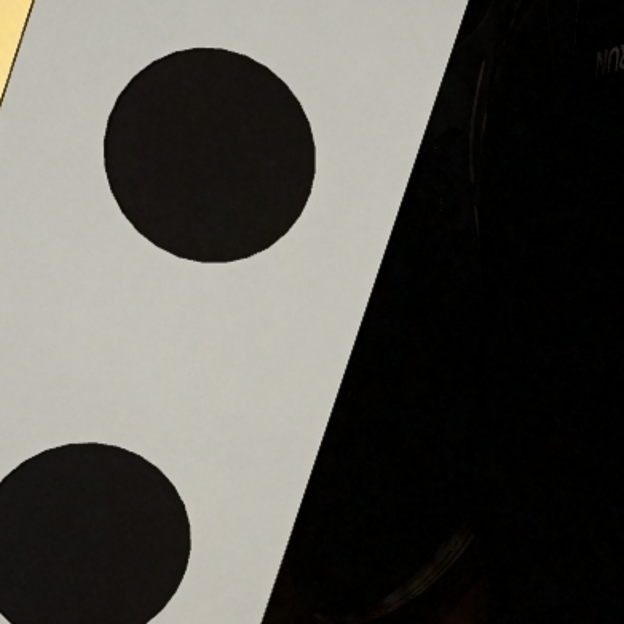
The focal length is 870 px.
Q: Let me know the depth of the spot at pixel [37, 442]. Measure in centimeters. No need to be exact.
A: 8 cm.
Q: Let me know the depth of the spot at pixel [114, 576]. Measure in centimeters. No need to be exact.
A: 8 cm.
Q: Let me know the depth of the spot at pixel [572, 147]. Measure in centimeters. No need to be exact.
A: 25 cm.
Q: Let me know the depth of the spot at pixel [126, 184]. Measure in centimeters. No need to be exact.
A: 8 cm.
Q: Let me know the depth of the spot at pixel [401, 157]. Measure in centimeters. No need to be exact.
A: 9 cm.
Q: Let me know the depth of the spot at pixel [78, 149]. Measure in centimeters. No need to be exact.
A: 8 cm.
